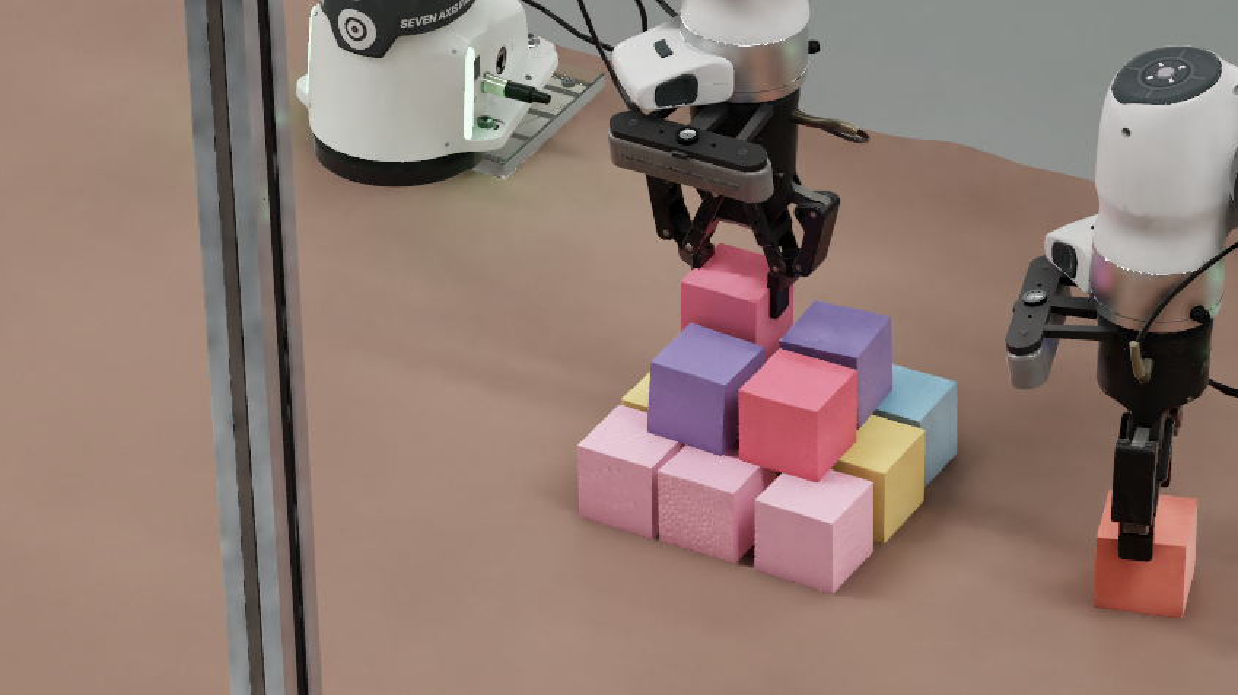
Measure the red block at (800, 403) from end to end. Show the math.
Physical size ≈ 8.3 cm
Opposite edges: (781, 472), (814, 358)
Size in pixels = √((814 − 781)² + (472 − 358)²) = 119 px
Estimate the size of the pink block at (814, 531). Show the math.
Physical size ≈ 8.6 cm
Opposite edges: (755, 530), (873, 532)
Size in pixels = √((873 − 755)² + (532 − 530)²) = 118 px
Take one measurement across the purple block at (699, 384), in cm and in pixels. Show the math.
Physical size ≈ 8.2 cm
Opposite edges: (680, 442), (717, 332)
Size in pixels = √((717 − 680)² + (442 − 332)²) = 116 px
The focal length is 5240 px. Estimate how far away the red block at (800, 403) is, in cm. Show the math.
Distance from the camera = focal length × physical size ÷ size in pixels = 5240 × 8.3 ÷ 119 = 365.5 cm
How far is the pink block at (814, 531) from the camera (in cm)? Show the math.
Distance from the camera = focal length × physical size ÷ size in pixels = 5240 × 8.6 ÷ 118 = 381.9 cm
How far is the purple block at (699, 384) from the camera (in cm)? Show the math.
Distance from the camera = focal length × physical size ÷ size in pixels = 5240 × 8.2 ÷ 116 = 370.4 cm
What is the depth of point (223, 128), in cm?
284.4
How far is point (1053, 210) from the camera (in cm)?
404.2
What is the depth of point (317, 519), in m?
3.719
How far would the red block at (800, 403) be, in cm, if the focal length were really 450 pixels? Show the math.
Distance from the camera = focal length × physical size ÷ size in pixels = 450 × 8.3 ÷ 119 = 31.4 cm
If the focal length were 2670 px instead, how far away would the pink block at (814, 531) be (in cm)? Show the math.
Distance from the camera = focal length × physical size ÷ size in pixels = 2670 × 8.6 ÷ 118 = 194.6 cm
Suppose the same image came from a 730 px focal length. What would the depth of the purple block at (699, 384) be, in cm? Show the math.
Distance from the camera = focal length × physical size ÷ size in pixels = 730 × 8.2 ÷ 116 = 51.6 cm
